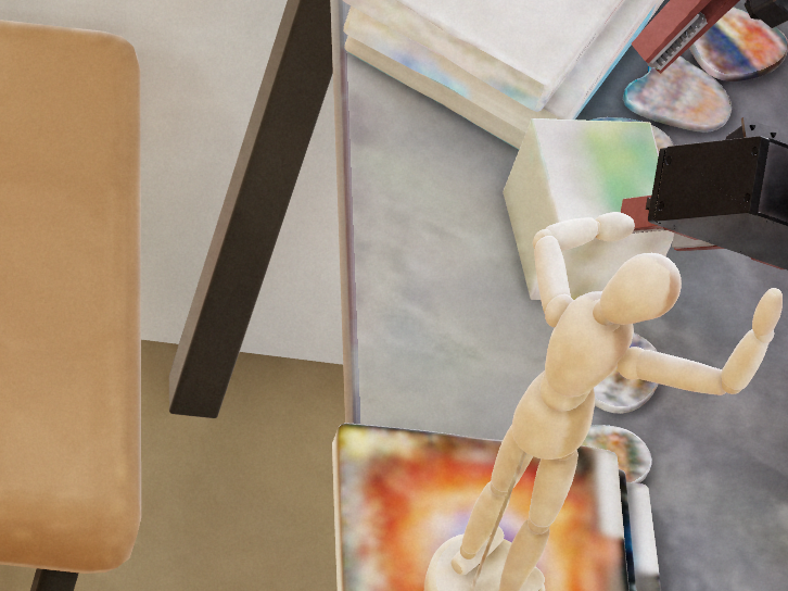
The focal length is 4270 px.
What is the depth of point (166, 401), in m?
3.42
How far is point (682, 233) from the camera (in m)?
2.40
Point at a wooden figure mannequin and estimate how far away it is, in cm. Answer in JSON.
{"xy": [465, 573], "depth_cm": 235.4}
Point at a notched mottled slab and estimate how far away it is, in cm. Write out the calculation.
Location: (703, 100)
Edge pixels: (639, 78), (731, 112)
Span in the image = √((731 − 639)² + (112 − 78)²) = 98 px
Physical span ≈ 6.2 cm
Depth = focal length × physical span / span in the image = 4270 × 6.2 / 98 = 270.1 cm
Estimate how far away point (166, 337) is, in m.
3.45
